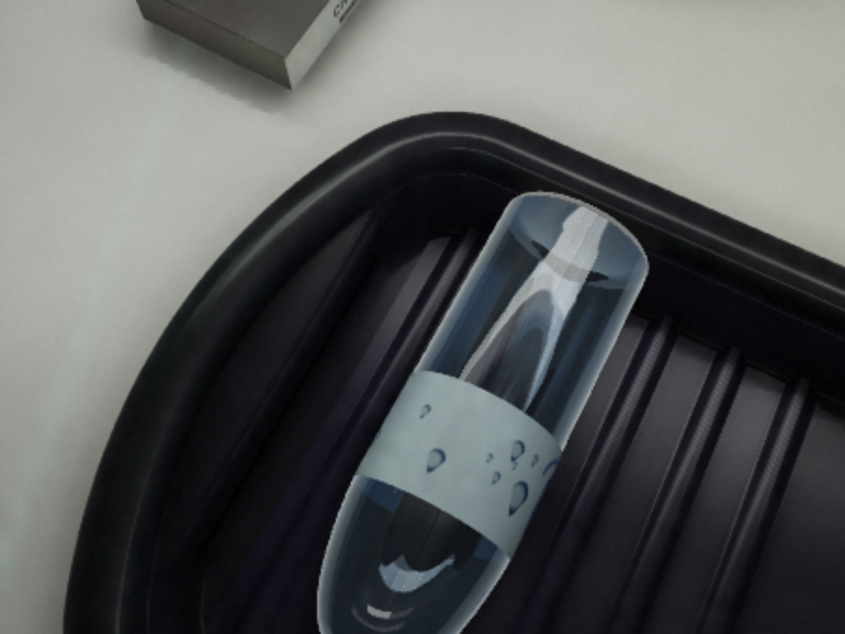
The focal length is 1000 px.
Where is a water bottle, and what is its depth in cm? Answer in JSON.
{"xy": [450, 509], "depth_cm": 18.8}
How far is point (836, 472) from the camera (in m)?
0.23
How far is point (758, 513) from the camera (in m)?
0.22
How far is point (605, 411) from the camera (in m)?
0.23
